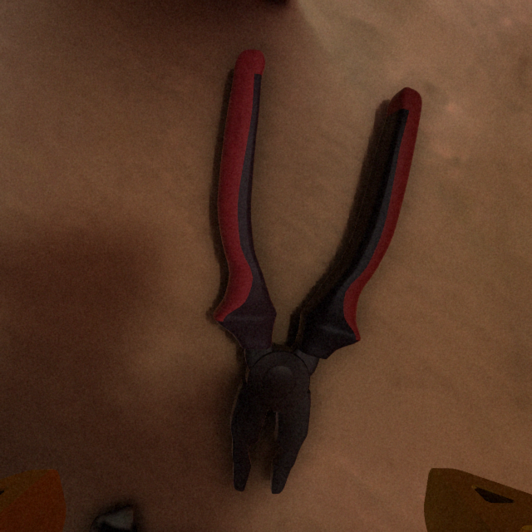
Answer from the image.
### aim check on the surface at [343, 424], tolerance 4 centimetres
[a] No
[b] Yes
[a]

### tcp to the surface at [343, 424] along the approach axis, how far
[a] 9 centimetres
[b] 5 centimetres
[a]

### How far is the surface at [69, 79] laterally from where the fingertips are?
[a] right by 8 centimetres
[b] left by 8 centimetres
[b]

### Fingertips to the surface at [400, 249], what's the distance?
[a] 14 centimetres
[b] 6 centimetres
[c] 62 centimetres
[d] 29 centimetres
[a]

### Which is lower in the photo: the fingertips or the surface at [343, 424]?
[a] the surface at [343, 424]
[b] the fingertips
[b]

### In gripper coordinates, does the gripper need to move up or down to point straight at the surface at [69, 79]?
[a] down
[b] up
[b]

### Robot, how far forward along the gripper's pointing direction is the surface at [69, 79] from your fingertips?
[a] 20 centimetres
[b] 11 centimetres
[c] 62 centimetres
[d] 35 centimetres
[b]

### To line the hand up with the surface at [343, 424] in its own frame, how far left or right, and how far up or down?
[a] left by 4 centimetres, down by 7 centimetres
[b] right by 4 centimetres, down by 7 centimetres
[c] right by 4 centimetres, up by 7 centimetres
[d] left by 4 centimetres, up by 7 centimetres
[b]

